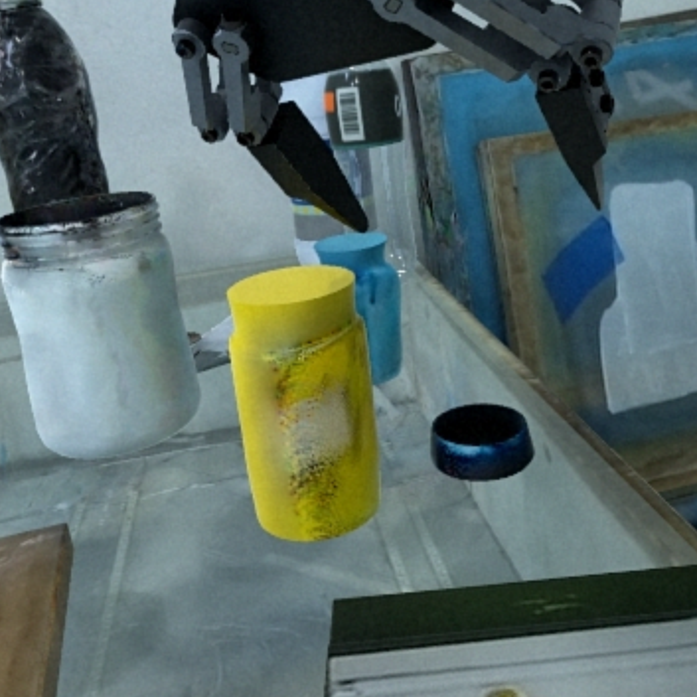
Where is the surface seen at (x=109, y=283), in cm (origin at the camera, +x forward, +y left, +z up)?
(40.8, 12.2, 3.4)

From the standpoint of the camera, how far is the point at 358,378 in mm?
332

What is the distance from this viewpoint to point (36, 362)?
1.400 ft

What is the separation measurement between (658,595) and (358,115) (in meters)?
0.43

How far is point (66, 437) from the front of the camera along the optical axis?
1.425ft

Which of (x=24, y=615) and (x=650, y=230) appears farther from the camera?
(x=650, y=230)

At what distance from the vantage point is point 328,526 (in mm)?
345

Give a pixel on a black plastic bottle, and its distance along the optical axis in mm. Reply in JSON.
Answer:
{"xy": [36, 139], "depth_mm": 570}

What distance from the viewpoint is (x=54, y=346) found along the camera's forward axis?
417 mm

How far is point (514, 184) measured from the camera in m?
0.90

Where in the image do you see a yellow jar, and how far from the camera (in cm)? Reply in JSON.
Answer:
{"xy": [309, 309], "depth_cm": 31.2}

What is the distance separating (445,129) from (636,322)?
32.5cm

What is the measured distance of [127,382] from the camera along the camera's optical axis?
0.43m

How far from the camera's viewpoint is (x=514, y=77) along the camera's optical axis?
19.8 centimetres

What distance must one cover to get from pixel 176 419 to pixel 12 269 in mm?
118

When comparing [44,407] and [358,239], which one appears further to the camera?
[358,239]

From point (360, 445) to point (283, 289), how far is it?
0.07 meters

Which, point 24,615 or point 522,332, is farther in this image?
point 522,332

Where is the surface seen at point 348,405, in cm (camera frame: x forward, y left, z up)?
(33.1, 0.0, -2.3)
